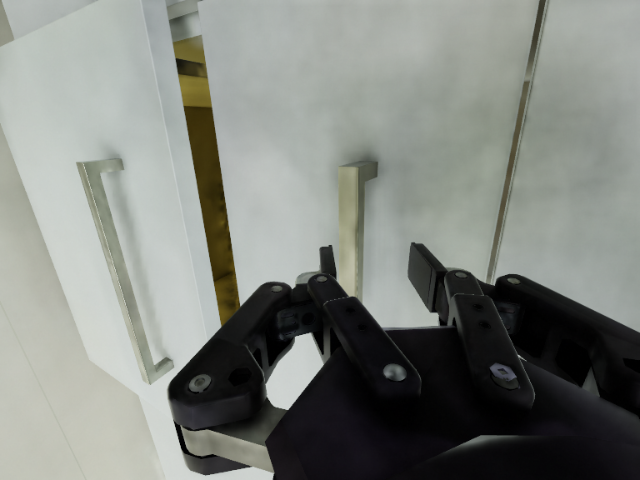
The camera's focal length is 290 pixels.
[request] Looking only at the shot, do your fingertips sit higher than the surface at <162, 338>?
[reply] yes
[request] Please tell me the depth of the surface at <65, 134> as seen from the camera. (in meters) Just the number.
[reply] 0.298
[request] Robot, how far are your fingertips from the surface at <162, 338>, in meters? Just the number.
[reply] 0.284
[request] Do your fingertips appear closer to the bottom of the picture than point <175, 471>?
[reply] no
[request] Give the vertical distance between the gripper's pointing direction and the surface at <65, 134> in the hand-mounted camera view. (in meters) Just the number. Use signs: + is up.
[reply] +0.061
